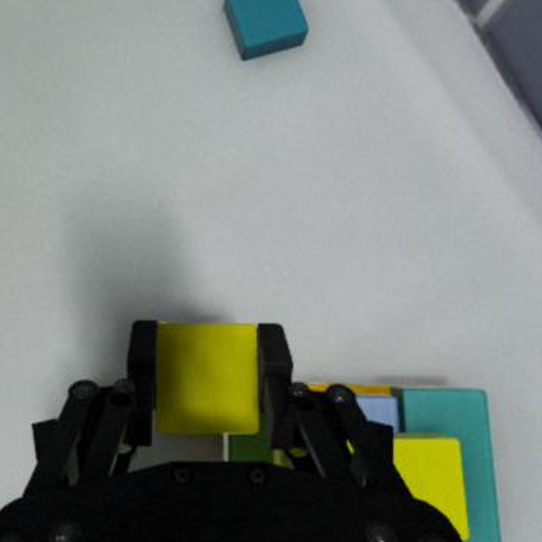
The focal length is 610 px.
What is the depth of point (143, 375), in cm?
16.1
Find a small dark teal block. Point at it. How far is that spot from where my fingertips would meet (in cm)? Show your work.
Where the fingertips would meet: at (207, 352), depth ≈ 17.8 cm
Small dark teal block: at (266, 14), depth ≈ 27.1 cm
Ahead = object depth - fingertip depth = 27.1 - 17.8 = 9.3 cm
Right of the fingertips ≈ 2.9 cm
Down from the fingertips ≈ -12.6 cm
Straight-line distance = √(ahead² + right² + down²) = √(9.3² + 2.9² + (-12.6)²) = 15.9 cm
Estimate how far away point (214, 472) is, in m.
0.127
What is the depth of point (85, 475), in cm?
12.9
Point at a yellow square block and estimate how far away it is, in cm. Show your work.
Position in the image: (192, 378)
Edges: (207, 432), (208, 323)
Span in pixels = √((208 - 207)² + (432 - 323)²) = 109 px
Physical span ≈ 3.0 cm
Distance = focal length · physical span / span in pixels = 610 · 3.0 / 109 = 16.8 cm
